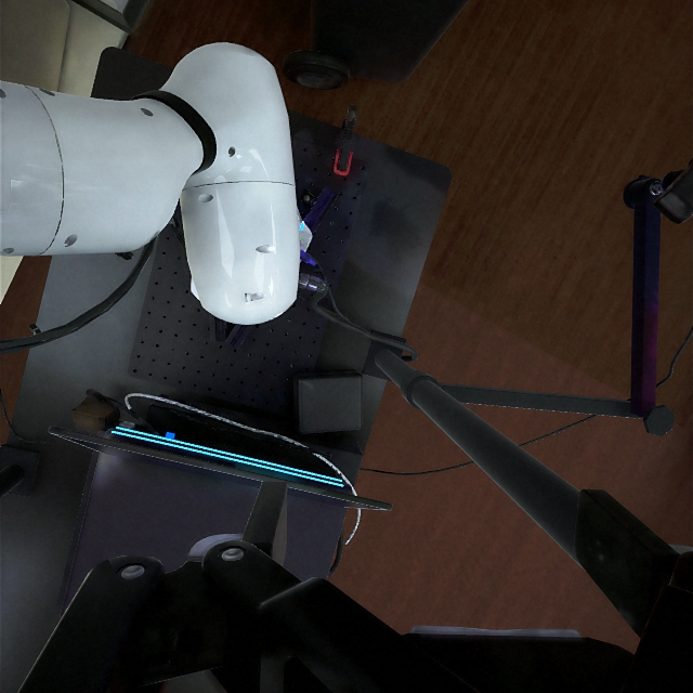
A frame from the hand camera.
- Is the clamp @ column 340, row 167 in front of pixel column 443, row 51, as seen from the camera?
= yes
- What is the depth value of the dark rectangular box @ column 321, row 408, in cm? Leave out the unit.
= 88.2
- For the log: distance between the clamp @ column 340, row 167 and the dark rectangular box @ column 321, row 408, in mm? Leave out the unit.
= 401
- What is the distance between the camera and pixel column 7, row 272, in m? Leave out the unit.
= 1.594
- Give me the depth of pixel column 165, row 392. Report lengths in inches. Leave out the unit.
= 35.8
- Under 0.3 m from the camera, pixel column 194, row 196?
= no
